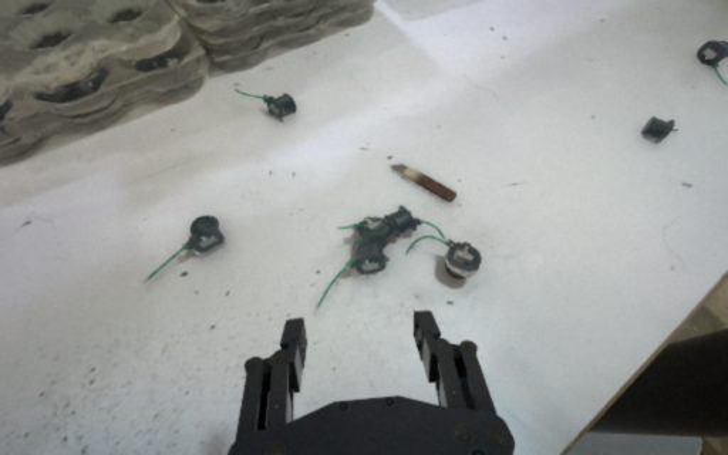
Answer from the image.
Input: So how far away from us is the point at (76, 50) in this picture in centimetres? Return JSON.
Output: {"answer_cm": 50.4}
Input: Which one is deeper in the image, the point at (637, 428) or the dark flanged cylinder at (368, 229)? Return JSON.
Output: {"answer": "point at (637, 428)"}
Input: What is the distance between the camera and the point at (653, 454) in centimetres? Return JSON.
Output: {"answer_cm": 80.4}
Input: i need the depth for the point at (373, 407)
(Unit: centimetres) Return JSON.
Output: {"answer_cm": 11.6}
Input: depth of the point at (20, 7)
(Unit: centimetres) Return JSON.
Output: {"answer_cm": 59.3}
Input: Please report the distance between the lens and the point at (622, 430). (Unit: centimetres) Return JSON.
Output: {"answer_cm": 60.9}
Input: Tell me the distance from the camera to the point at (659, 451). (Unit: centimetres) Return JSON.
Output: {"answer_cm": 80.7}
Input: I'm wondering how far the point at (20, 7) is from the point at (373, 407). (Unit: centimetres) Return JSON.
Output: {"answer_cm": 90.5}
